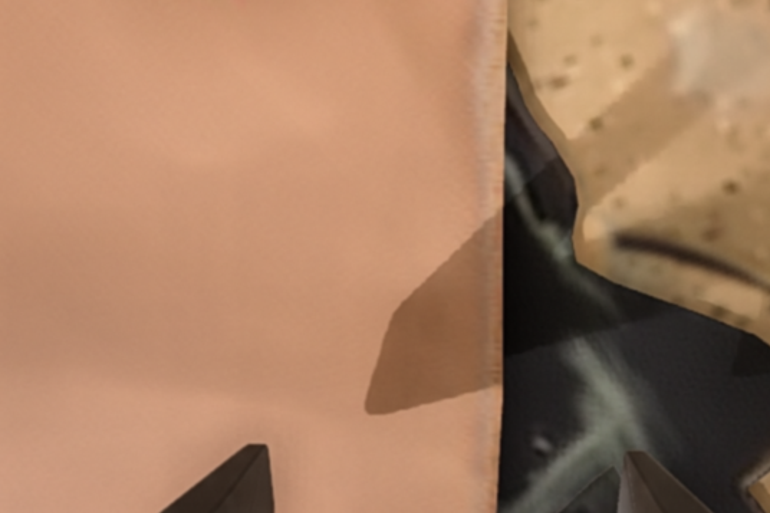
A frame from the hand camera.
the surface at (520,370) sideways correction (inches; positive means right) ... +0.5
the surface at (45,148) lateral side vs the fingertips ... left
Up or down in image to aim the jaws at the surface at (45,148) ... up
